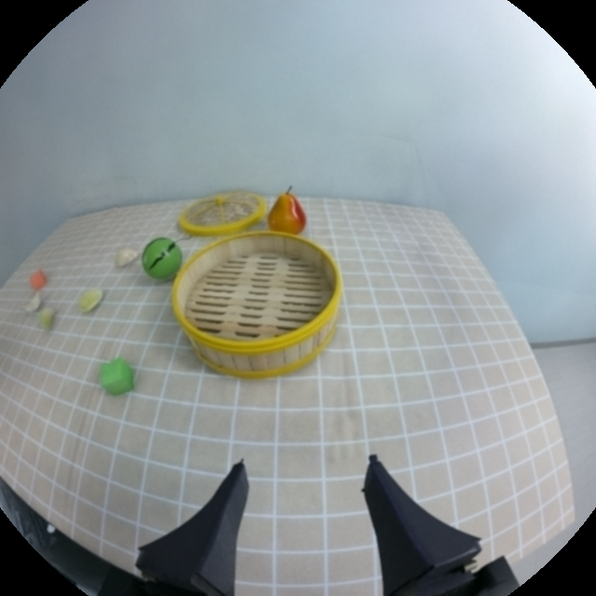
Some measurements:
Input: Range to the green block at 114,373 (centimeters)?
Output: 23.7 cm
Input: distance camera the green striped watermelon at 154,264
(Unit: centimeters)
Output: 35.2 cm
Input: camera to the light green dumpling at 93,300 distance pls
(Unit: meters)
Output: 0.348 m
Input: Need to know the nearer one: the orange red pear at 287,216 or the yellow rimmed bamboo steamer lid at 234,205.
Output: the orange red pear
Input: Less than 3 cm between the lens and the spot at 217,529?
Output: nope
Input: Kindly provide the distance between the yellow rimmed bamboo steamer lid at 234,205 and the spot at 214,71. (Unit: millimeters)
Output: 360 mm
